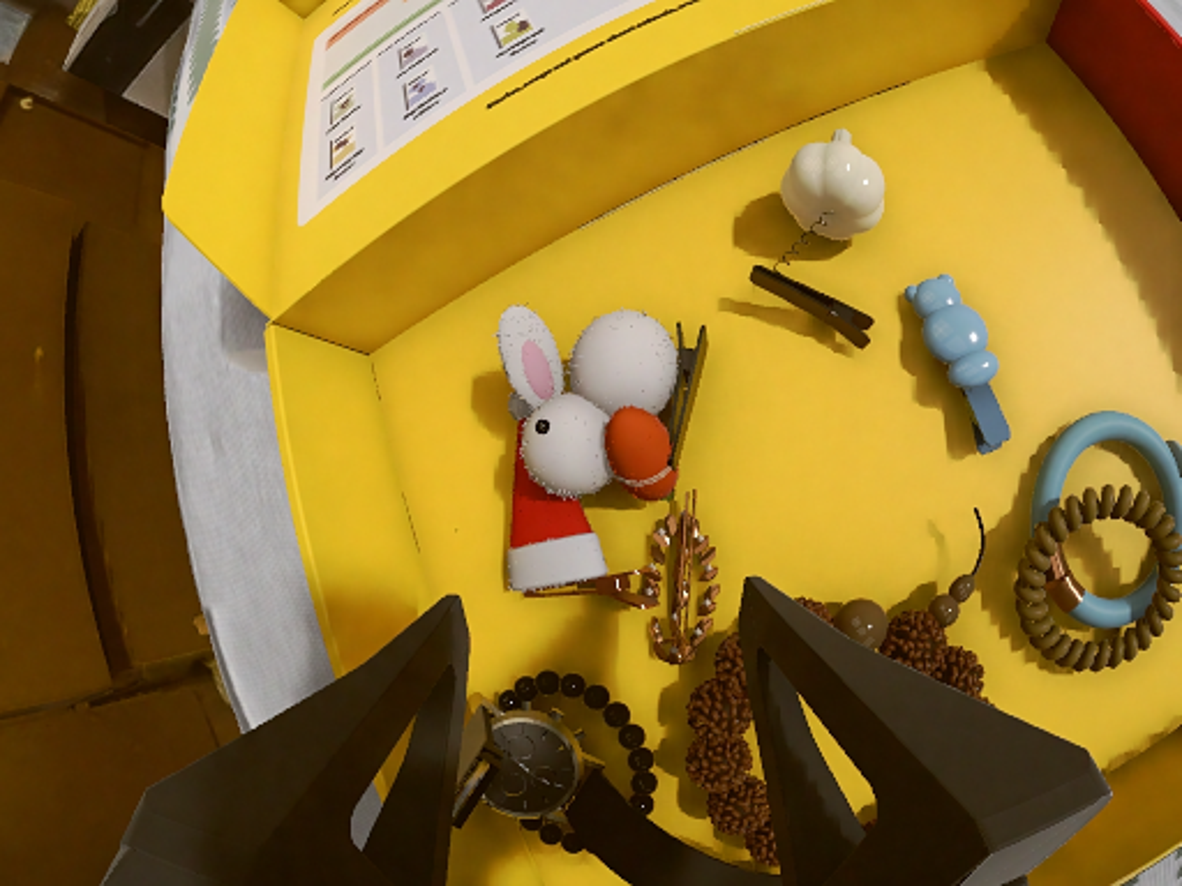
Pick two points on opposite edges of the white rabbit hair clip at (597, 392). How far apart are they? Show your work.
True span ≈ 5.2 cm
Endpoints: (594, 493), (601, 316)
Span in the image = √((601 - 594)² + (493 - 316)²) = 177 px
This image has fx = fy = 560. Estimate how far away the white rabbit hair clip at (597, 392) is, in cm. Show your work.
Distance from the camera = focal length · true span / span in the image = 560 · 5.2 / 177 = 16.5 cm
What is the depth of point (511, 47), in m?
0.16
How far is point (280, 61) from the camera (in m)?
0.23
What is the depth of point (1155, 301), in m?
0.12
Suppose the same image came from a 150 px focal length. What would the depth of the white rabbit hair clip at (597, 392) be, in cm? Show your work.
Distance from the camera = focal length · true span / span in the image = 150 · 5.2 / 177 = 4.4 cm
